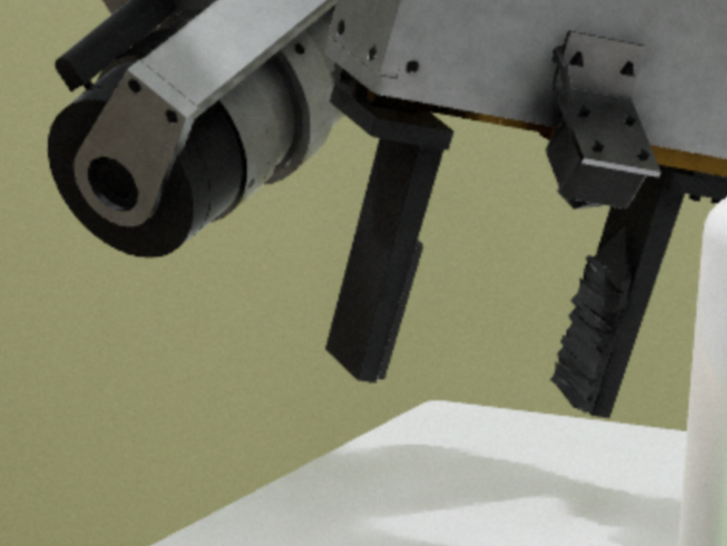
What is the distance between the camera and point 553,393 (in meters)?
2.50

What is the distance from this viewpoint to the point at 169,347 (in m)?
2.57

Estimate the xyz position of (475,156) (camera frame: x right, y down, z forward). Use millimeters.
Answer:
(67, -70, 2500)

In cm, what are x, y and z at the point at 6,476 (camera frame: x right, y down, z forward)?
(-22.1, 12.6, 261.3)

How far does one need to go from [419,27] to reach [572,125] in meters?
0.06

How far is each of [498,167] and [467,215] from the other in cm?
3.5

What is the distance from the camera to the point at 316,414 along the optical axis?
2.55 meters

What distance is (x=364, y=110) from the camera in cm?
128.1

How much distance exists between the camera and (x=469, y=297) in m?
2.51

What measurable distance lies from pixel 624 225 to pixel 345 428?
121.1 centimetres

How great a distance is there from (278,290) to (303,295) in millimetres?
16

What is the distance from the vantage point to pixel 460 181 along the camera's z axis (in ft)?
8.22

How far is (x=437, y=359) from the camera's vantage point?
2521mm

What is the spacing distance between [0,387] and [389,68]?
53.89 inches

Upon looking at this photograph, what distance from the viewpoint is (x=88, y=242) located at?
2.58 meters

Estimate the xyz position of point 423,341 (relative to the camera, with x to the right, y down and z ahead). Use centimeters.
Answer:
(3.6, 4.1, 252.3)

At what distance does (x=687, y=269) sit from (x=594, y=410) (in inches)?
44.69

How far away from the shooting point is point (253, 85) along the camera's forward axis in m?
1.38
